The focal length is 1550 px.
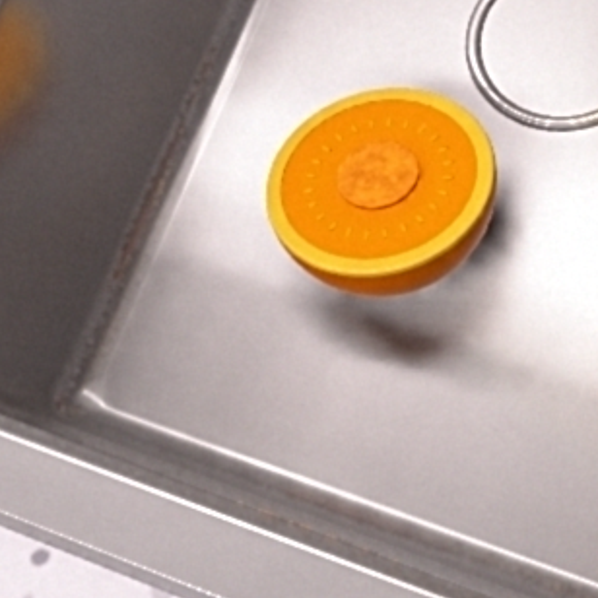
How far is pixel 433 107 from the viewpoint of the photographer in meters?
0.28

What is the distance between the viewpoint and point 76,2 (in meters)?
0.27

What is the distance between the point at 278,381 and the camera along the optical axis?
29.2 centimetres

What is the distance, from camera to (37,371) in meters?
0.29

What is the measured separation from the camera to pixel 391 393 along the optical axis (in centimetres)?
28.5

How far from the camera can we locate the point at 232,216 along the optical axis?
304mm

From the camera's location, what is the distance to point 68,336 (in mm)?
298

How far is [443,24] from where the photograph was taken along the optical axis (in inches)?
12.02
